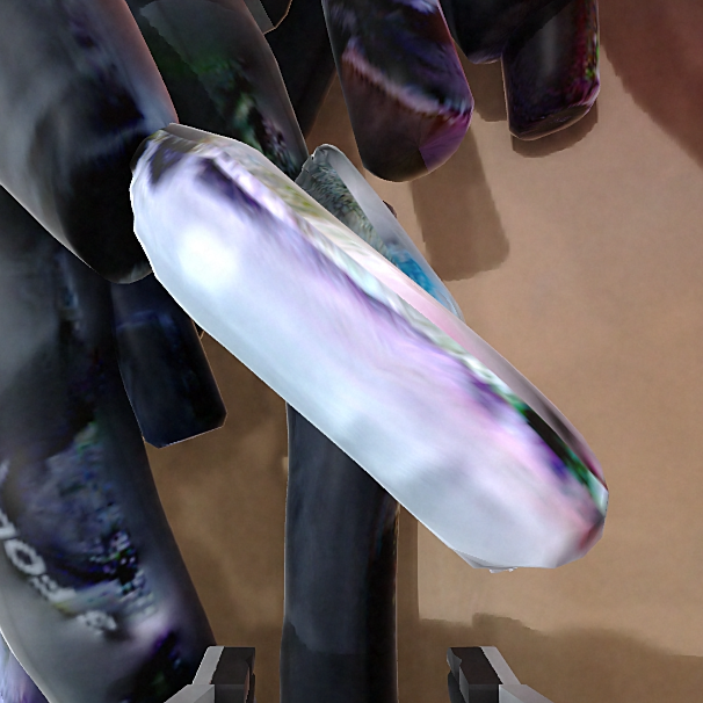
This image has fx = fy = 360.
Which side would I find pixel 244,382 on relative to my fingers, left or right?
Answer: Confirmed: left.
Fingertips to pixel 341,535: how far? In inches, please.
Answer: I'd put it at 1.5 in.
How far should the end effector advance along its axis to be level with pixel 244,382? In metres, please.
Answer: About 0.082 m.
